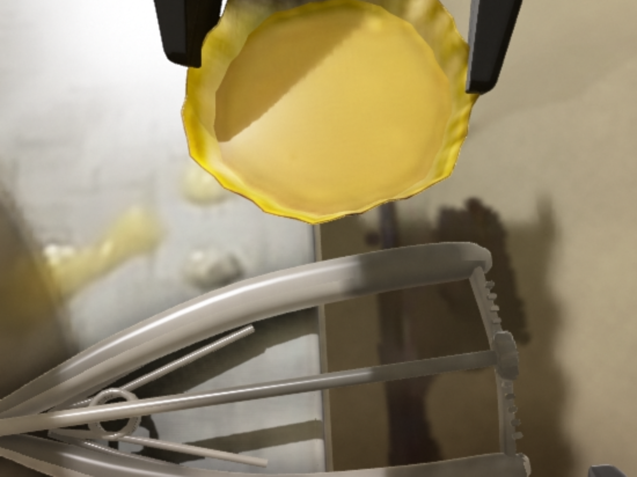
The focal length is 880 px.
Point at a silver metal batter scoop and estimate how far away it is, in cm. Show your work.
Location: (389, 271)
Endpoints: (68, 359), (518, 359)
Size in the image = 518 - 68 = 450 px
Actual size ≈ 10.4 cm
Distance = focal length * actual size / size in the image = 880 * 10.4 / 450 = 20.3 cm
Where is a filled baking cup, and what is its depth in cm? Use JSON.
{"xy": [385, 68], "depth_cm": 13.1}
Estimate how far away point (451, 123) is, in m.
0.127
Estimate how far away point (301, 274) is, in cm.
21.2
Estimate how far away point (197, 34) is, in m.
0.123
